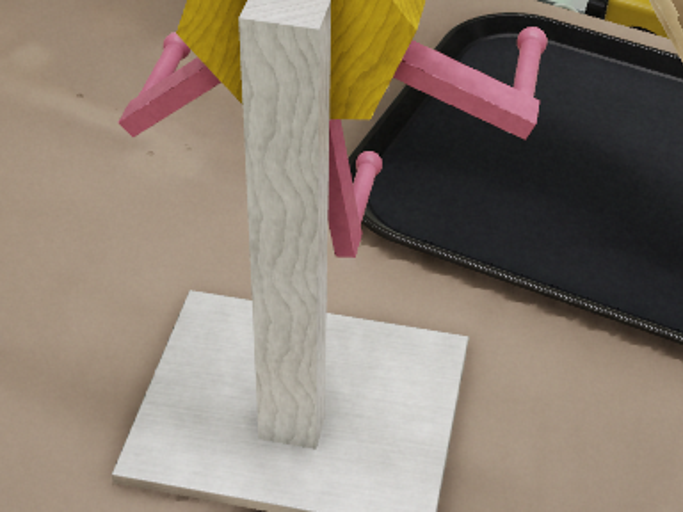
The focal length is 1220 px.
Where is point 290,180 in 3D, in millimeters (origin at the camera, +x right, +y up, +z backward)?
(-20, 30, -494)

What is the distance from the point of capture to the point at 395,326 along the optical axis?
677 mm

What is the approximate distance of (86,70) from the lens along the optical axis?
85.6 centimetres

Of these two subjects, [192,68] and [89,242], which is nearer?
[192,68]

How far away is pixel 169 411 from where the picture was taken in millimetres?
631

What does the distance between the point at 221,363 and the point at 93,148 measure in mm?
212

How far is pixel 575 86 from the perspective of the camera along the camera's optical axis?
0.849 meters

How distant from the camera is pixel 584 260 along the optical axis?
2.374 feet

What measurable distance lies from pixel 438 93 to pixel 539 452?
228 millimetres

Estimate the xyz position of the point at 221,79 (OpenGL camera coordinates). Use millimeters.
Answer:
(-48, 71, -494)

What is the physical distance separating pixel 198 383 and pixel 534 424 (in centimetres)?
17.8

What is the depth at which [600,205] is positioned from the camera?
759mm

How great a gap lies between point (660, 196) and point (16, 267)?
39.5 centimetres

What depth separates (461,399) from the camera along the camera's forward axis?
2.137 feet

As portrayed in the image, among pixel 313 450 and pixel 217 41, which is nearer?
pixel 217 41

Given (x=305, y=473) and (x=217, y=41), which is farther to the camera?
(x=305, y=473)

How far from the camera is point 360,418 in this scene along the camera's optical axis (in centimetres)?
63.0
